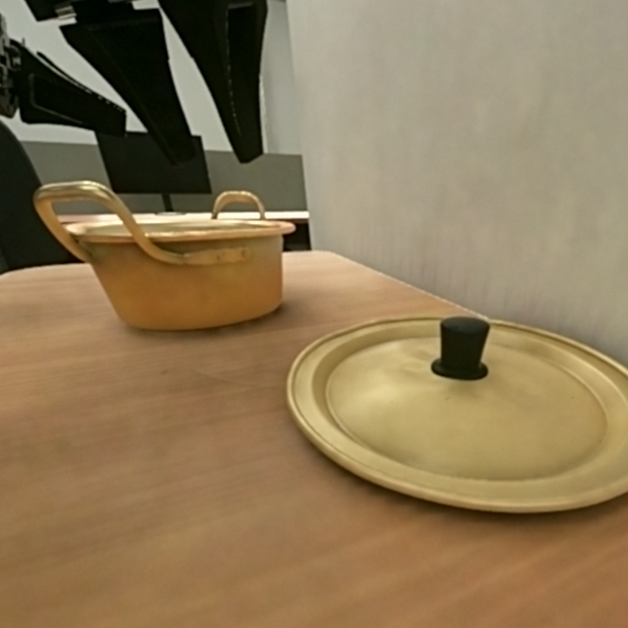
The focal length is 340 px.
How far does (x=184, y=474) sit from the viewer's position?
0.120 m

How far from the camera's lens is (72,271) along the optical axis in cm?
55.2

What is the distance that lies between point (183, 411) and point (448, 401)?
12.0 centimetres

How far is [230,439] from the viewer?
5.39 inches

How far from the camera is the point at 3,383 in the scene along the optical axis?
0.684 ft

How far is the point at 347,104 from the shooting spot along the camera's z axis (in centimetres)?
51.6

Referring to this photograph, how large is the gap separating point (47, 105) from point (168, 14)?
0.832 feet

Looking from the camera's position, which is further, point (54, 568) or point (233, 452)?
point (233, 452)

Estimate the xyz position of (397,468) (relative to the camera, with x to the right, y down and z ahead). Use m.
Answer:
(0.029, 0.053, 0.099)

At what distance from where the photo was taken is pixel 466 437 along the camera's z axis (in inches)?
4.35

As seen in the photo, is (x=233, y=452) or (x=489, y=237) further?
(x=489, y=237)

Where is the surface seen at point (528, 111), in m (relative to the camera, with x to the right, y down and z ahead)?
(0.141, -0.118, 0.221)

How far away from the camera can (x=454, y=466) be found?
4.04 inches

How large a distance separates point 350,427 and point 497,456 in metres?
0.058

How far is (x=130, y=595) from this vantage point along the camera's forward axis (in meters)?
0.079

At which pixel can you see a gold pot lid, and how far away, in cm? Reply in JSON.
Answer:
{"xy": [386, 419], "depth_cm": 12.8}

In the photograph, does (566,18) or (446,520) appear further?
(566,18)

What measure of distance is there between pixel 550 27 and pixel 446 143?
103 mm
